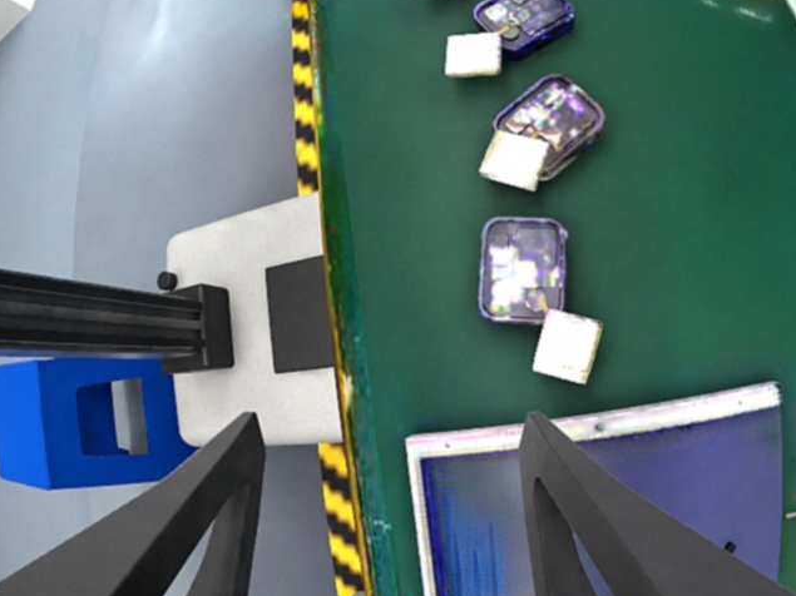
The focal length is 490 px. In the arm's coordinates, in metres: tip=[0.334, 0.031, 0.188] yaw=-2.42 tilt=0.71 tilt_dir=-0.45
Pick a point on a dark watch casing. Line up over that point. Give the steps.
Dark watch casing: at (532, 24)
Where the gripper would land: (479, 389)
Offset right in the image ≈ 0.038 m
Offset up in the image ≈ 0.187 m
Image right, in the arm's axes = (cos(yaw), sin(yaw)) = (cos(-2.42), sin(-2.42)) = (-0.751, -0.661)
Image up, in the arm's axes = (-sin(yaw), cos(yaw)) = (0.661, -0.751)
Move = offset right * image right + offset up * image up = 0.038 * (-0.751, -0.661) + 0.187 * (0.661, -0.751) = (0.095, -0.166) m
Goal = tip + move = (0.334, 0.031) + (0.095, -0.166) = (0.429, -0.135) m
Length of the move = sqrt(0.095^2 + (-0.166)^2) = 0.191 m
Lined up before the move (within 0.02 m)? 0.191 >= 0.02, so no
